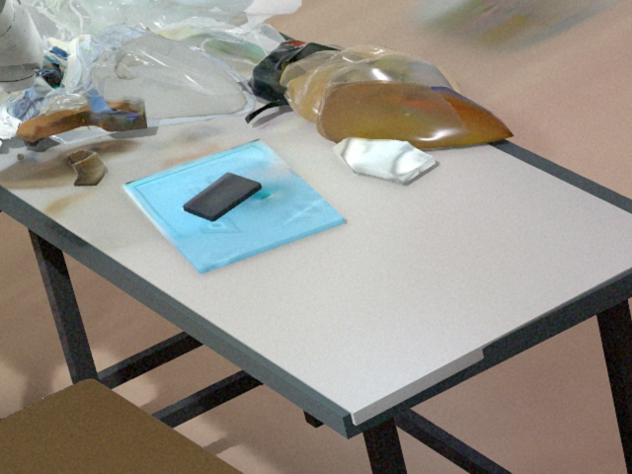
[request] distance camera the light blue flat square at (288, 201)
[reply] 4.45 m or so.
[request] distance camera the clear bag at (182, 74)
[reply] About 4.74 m.
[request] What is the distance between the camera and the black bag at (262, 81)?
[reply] Roughly 4.74 m.
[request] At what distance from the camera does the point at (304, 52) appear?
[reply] It's about 4.73 m away.
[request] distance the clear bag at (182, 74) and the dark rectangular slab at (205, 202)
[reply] ~0.33 m
